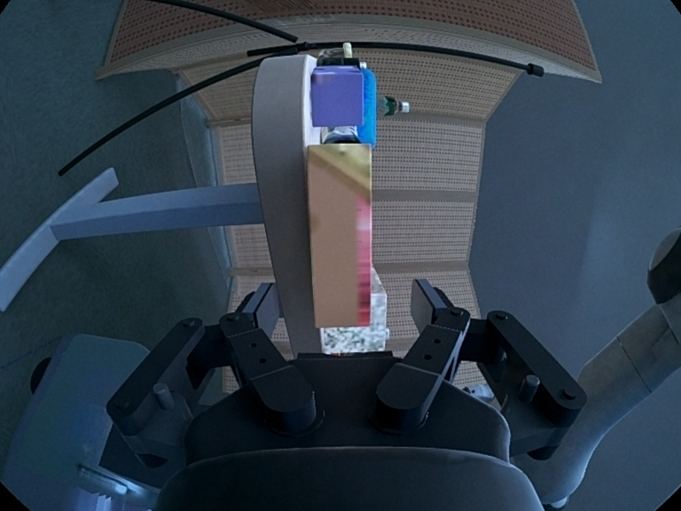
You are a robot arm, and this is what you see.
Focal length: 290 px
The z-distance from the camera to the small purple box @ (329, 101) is six inches.
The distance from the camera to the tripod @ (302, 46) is twenty-two inches.
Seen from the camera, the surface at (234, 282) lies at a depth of seventy-four inches.
